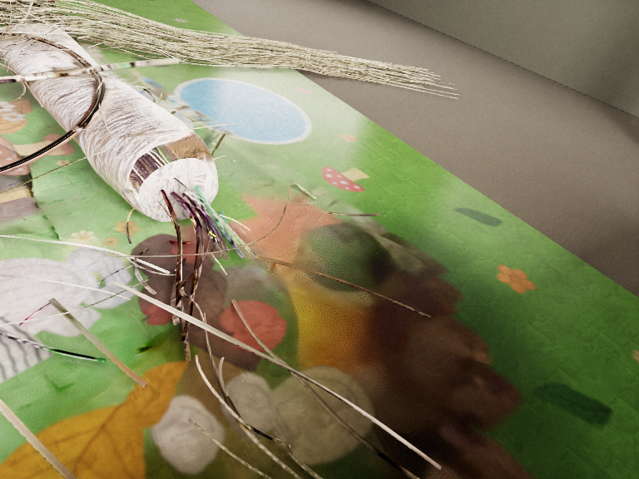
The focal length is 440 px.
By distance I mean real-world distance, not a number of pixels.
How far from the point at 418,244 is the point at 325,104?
52.6cm

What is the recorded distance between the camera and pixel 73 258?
1.597 ft

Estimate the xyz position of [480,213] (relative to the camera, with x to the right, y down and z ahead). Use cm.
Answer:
(28.5, -4.6, 78.0)

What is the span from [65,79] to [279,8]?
137.3 centimetres

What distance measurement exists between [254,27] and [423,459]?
149.6cm

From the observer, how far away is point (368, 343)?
48.2 centimetres

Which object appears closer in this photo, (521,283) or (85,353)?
(85,353)

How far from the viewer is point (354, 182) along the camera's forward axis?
768mm

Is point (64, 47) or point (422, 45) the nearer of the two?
point (64, 47)

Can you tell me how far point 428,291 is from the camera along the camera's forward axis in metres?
0.576

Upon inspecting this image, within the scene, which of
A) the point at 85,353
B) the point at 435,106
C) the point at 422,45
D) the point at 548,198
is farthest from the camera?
the point at 422,45

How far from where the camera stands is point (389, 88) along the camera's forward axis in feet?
4.232

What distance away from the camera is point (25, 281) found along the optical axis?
1.471ft

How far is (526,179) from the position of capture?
3.183ft

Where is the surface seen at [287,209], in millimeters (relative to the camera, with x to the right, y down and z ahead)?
(-48, -44, 655)

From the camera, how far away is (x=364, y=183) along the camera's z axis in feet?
2.538

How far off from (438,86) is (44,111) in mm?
1123
